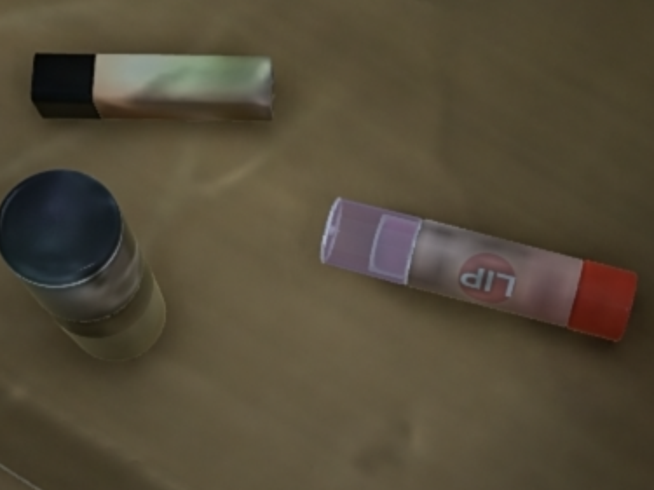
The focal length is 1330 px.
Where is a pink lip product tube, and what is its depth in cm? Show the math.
Location: (558, 286)
Edges: (413, 251), (631, 308)
Span in the image = √((631 - 413)² + (308 - 251)²) = 225 px
Physical span ≈ 5.2 cm
Depth = focal length · physical span / span in the image = 1330 · 5.2 / 225 = 30.7 cm
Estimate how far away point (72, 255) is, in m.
0.252
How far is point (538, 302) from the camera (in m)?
0.307
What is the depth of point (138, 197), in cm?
32.1
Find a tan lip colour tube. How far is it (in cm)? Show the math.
Location: (129, 89)
Edges: (31, 85), (275, 89)
Span in the image = √((275 - 31)² + (89 - 85)²) = 244 px
Physical span ≈ 5.6 cm
Depth = focal length · physical span / span in the image = 1330 · 5.6 / 244 = 30.5 cm
